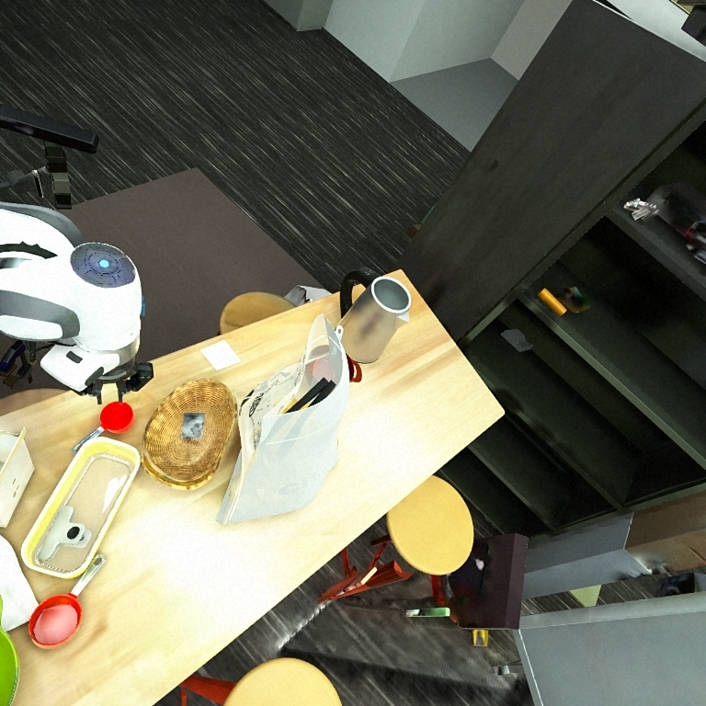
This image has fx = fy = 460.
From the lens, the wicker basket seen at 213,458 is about 0.954 meters away.
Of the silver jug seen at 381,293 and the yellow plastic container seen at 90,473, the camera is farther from the silver jug.
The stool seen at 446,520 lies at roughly 1.510 meters from the camera.
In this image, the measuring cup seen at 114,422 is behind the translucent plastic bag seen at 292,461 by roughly 0.194 meters.
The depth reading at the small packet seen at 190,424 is 0.999 meters.
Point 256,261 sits 2.680 meters from the camera.
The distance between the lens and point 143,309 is 0.748 meters.
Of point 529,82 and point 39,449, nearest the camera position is point 39,449.
